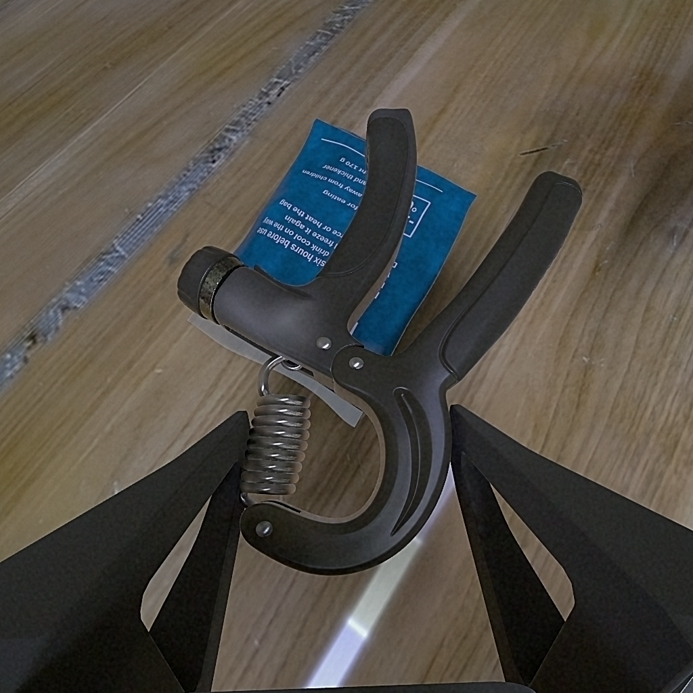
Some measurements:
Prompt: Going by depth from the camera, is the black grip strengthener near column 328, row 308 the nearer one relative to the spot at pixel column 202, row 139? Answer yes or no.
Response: yes

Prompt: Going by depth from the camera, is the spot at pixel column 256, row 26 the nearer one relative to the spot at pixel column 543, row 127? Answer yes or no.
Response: no

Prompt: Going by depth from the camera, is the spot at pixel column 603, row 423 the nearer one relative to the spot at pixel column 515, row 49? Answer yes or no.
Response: yes

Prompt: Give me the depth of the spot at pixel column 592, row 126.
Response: 27.8 cm

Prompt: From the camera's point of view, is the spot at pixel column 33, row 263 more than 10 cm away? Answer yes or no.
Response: yes

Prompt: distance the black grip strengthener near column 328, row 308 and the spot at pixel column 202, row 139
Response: 24.2 cm

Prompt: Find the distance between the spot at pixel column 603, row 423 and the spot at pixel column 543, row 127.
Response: 21.5 cm

